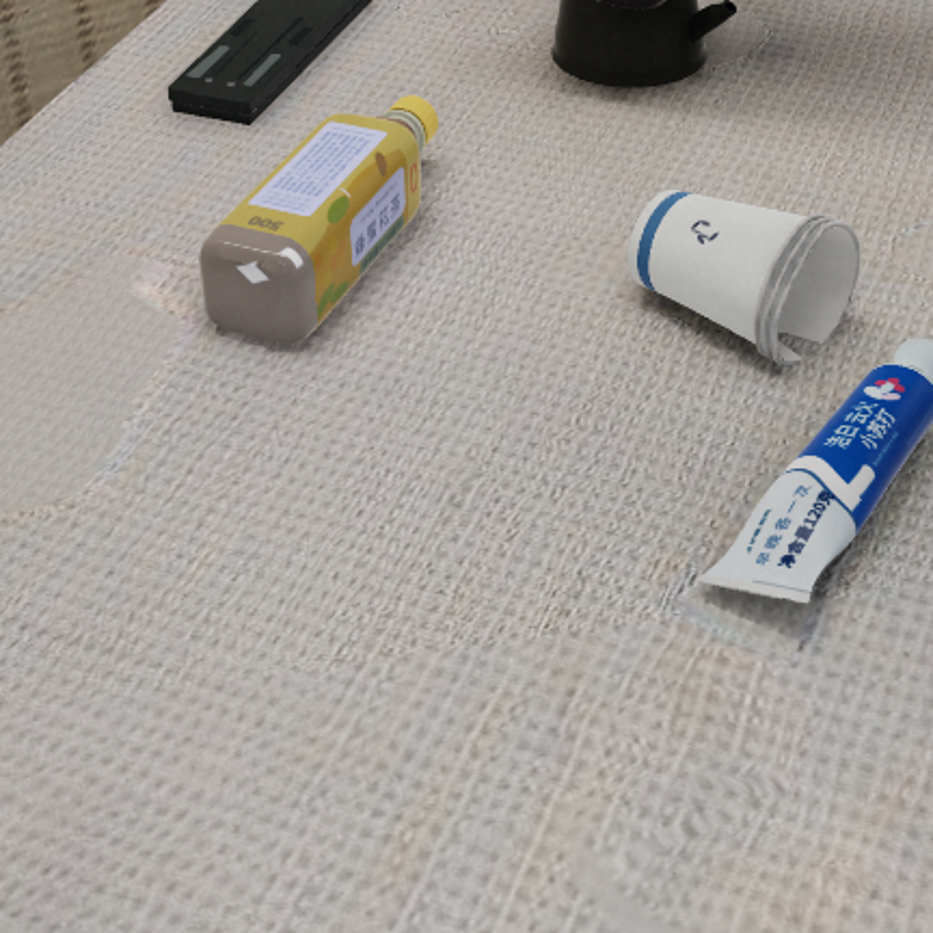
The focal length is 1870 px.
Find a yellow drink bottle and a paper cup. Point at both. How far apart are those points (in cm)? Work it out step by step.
Yellow drink bottle: at (368, 176), depth ~ 101.6 cm
Paper cup: at (830, 247), depth ~ 95.5 cm
Gap in the image plane ~ 23.6 cm
Depth gap = 101.6 - 95.5 = 6.1 cm
Distance = sqrt(gap in the image plane**2 + depth gap**2) = sqrt(23.6**2 + 6.1**2) = 24.4 cm
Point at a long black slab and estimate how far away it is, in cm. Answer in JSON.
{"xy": [240, 89], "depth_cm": 118.4}
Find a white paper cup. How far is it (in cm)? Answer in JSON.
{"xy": [687, 253], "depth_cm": 95.2}
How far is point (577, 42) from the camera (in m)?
1.19
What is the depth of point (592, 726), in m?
0.77
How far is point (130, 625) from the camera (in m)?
0.83
